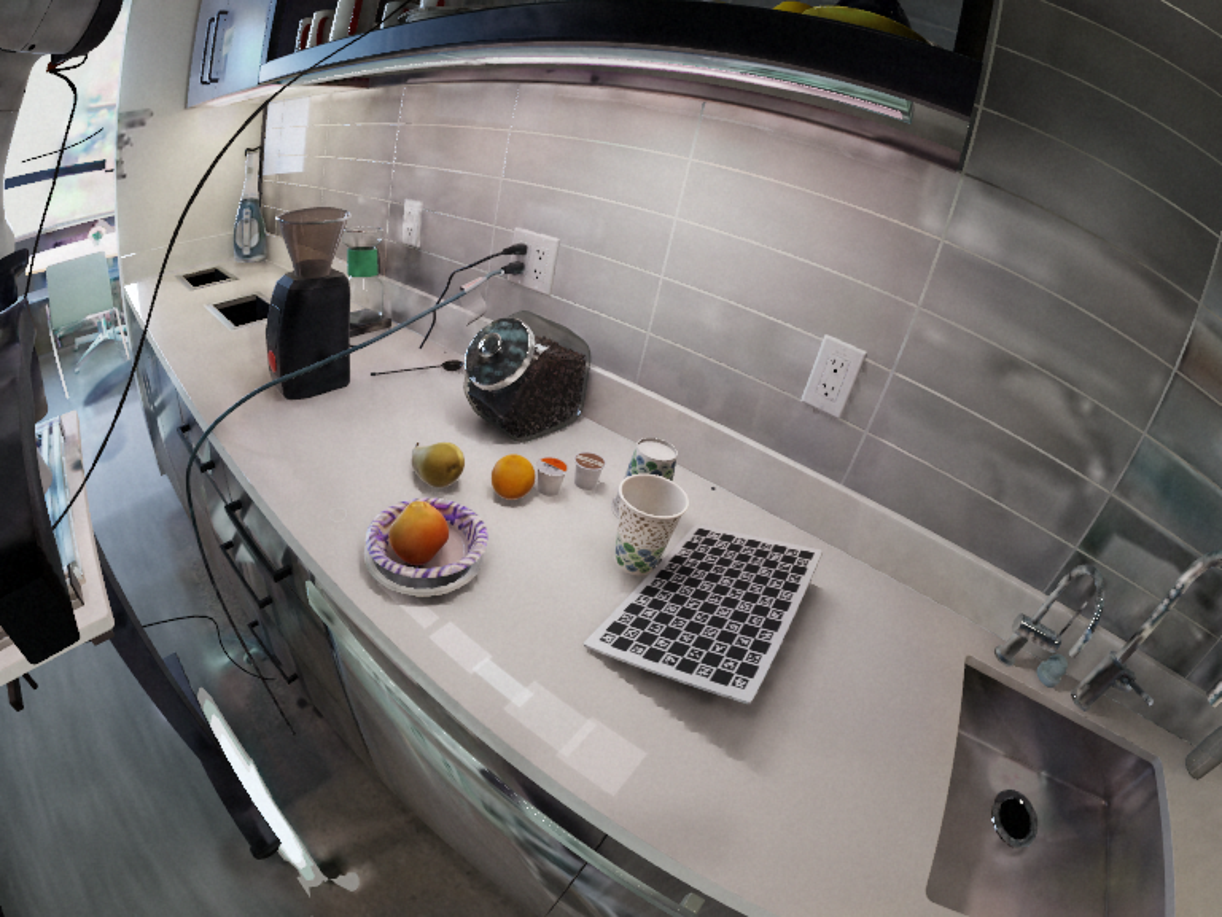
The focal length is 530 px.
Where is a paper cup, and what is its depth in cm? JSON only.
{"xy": [645, 529], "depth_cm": 62.6}
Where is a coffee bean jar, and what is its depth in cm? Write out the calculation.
Pixel: (554, 401)
Endpoints: (497, 428), (570, 330)
Size in the image = sqrt((570 - 497)**2 + (428 - 330)**2) = 122 px
Actual size ~ 20.3 cm
Distance = focal length * actual size / size in the image = 530 * 20.3 / 122 = 88.2 cm
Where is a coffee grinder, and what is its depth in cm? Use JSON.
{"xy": [317, 325], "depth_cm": 81.9}
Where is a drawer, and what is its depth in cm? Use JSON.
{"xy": [312, 639], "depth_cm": 78.4}
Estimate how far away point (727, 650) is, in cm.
53.2
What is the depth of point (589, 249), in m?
0.90
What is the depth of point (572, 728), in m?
0.47
